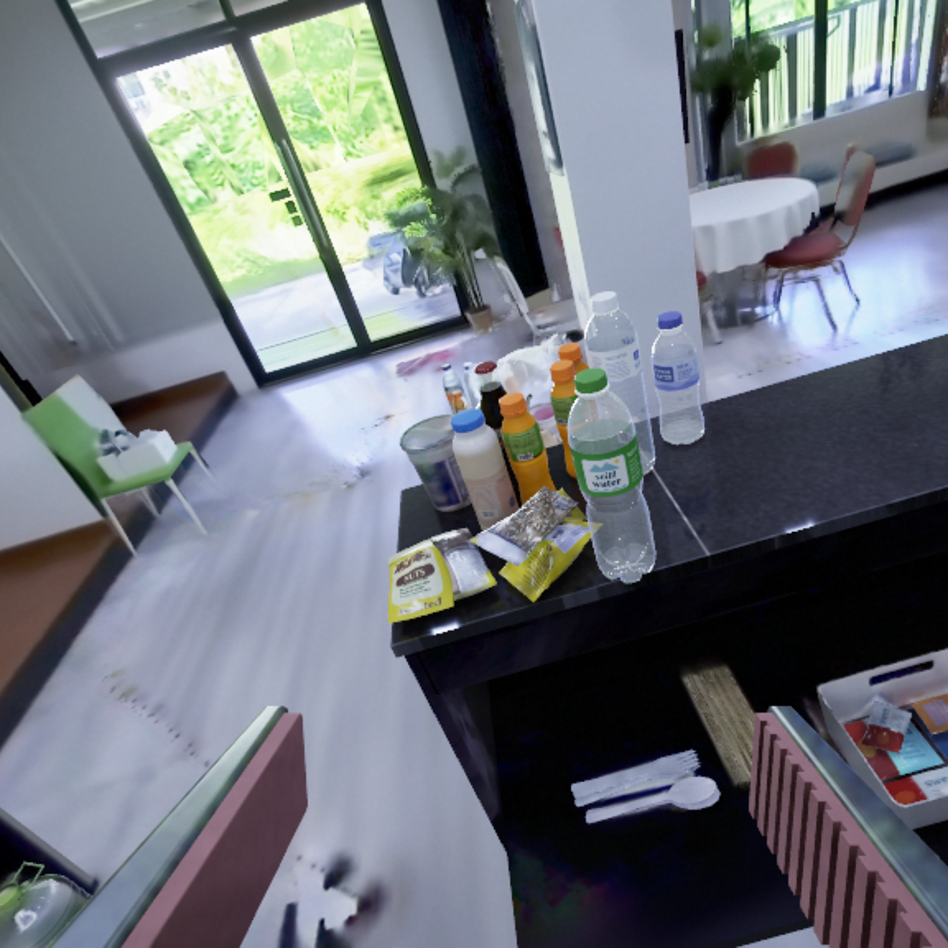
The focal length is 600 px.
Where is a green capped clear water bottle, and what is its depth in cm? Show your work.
Location: (606, 423)
Opposite edges: (581, 491), (643, 477)
Apparent size = √((643 − 581)² + (491 − 477)²) = 64 px
Actual size ≈ 6.1 cm
Depth = focal length × actual size ÷ apparent size = 600 × 6.1 ÷ 64 = 57.2 cm
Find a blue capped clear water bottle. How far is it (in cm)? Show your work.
Location: (677, 412)
Opposite edges: (671, 329), (683, 444)
Apparent size = √((683 − 671)² + (444 − 329)²) = 116 px
Actual size ≈ 15.9 cm
Depth = focal length × actual size ÷ apparent size = 600 × 15.9 ÷ 116 = 82.2 cm
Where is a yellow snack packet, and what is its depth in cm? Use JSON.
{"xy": [430, 581], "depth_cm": 67.4}
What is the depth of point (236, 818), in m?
0.082
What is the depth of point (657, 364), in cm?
77.8
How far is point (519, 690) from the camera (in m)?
1.050
